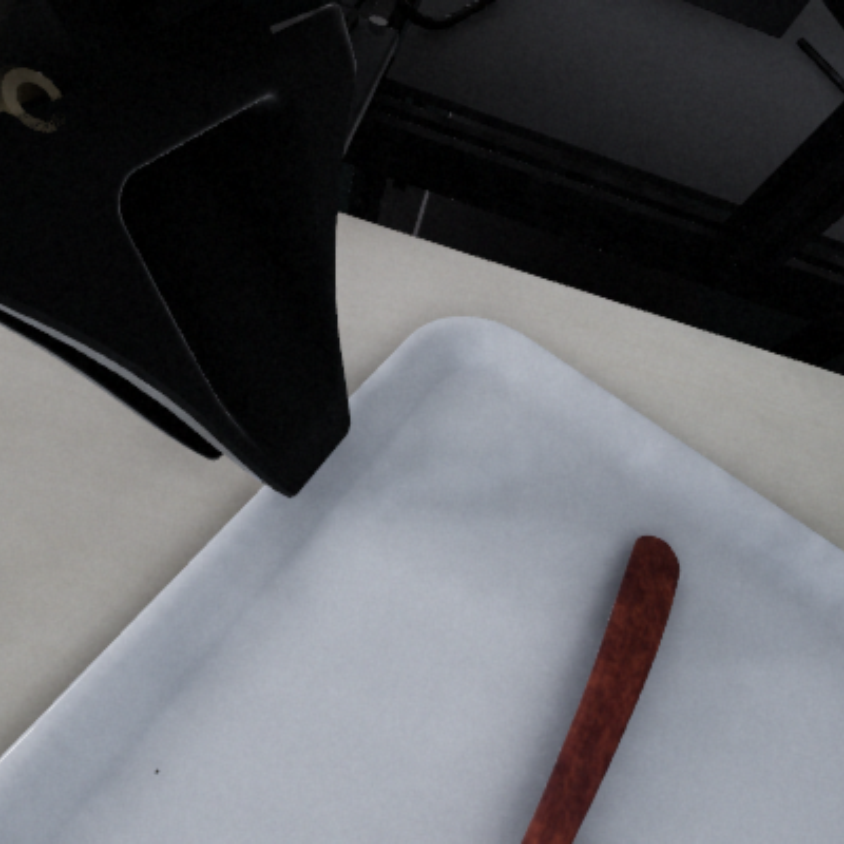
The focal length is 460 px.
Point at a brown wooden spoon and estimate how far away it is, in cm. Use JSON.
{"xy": [648, 581], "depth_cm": 13.4}
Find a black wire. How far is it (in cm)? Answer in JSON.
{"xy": [431, 22], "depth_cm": 29.9}
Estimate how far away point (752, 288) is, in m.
0.29
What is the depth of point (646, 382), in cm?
19.1
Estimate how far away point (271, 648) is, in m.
0.11
